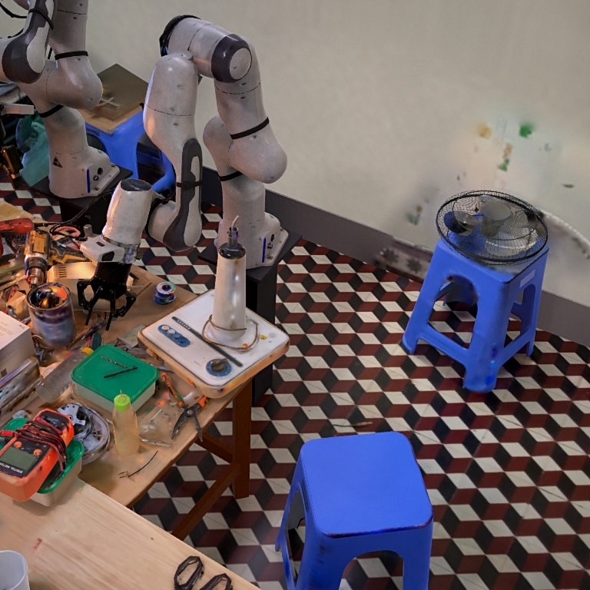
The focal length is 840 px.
**What distance is the blue stool at pixel x=386, y=477 from the camera at?**
The camera is 1.97 m from the blue stool at pixel x=386, y=477.

**How far is point x=294, y=522 from the blue stool at pixel x=386, y=477?**
I'd say 0.47 m.

**I need to know: is the orange digital multimeter at pixel x=31, y=457 nearer the camera than point x=117, y=133 is? (Y/N)**
Y

**how far away is point x=290, y=557 from the camera in this shot**
It's about 2.14 m away.

**What's the depth to point x=229, y=296?**
1.94 m or so.

**Is it point x=402, y=530 or point x=465, y=300 that's closer to the camera?**
Point x=402, y=530 is closer.

